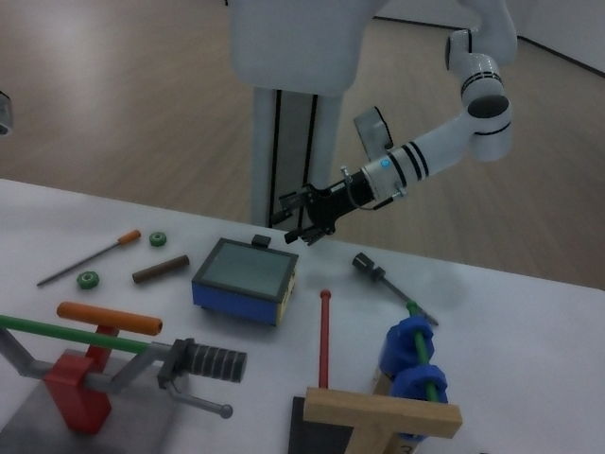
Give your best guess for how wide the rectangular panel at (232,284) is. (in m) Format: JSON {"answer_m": 0.135}
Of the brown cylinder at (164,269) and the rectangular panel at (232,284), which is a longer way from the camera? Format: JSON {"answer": "brown cylinder"}
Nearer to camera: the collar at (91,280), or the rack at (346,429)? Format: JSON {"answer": "rack"}
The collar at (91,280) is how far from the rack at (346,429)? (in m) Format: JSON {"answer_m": 0.405}
